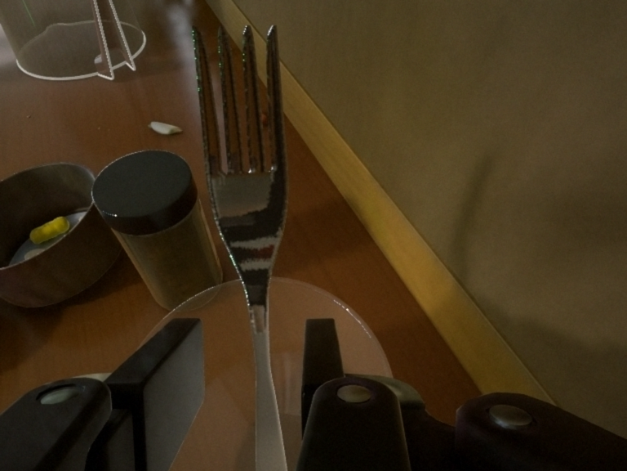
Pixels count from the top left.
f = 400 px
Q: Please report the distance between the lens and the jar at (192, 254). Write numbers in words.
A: Twenty centimetres
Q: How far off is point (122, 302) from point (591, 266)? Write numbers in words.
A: Twenty-three centimetres
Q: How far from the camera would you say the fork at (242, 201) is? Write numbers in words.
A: Eleven centimetres
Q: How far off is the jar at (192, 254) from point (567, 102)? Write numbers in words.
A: Seventeen centimetres
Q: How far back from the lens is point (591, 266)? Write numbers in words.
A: Thirteen centimetres
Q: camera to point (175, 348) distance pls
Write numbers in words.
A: Eight centimetres
